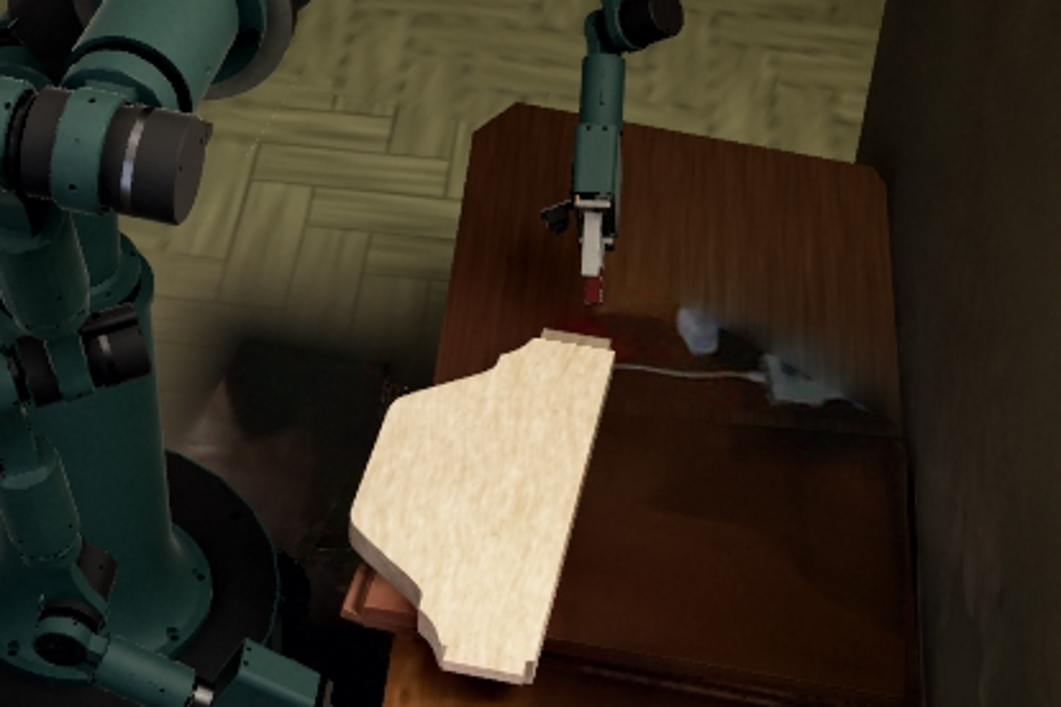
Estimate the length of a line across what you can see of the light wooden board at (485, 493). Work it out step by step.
Real size ≈ 21.3 cm
Edges: (368, 463), (575, 517)
Size in the image = √((575 − 368)² + (517 − 463)²) = 214 px
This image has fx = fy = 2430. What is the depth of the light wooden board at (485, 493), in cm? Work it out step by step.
Distance = focal length × real size / size in the image = 2430 × 21.3 / 214 = 241.9 cm
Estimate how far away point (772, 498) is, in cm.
242.7
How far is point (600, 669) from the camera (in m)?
2.265
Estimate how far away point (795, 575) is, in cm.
233.9
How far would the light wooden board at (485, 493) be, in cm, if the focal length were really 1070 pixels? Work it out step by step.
Distance = focal length × real size / size in the image = 1070 × 21.3 / 214 = 106.5 cm
